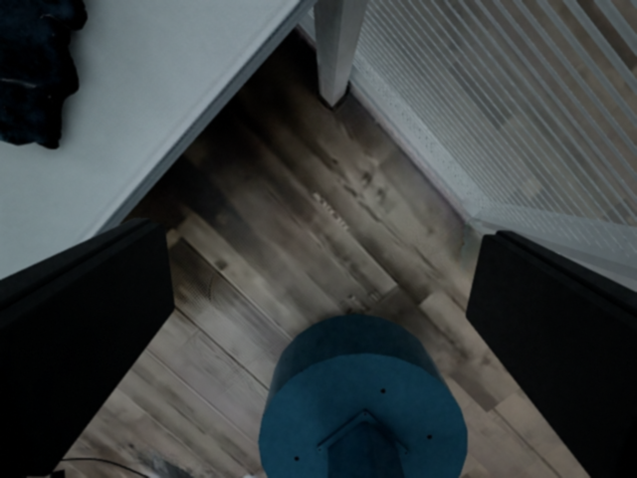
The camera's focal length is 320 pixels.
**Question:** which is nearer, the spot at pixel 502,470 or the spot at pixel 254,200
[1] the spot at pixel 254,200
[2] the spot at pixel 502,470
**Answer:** [1] the spot at pixel 254,200

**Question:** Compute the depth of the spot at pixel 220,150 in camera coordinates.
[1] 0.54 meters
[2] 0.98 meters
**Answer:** [2] 0.98 meters

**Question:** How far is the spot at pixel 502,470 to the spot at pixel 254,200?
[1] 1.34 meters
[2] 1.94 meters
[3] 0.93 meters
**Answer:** [1] 1.34 meters

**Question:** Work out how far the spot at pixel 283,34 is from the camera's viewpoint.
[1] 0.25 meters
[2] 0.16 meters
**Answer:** [1] 0.25 meters

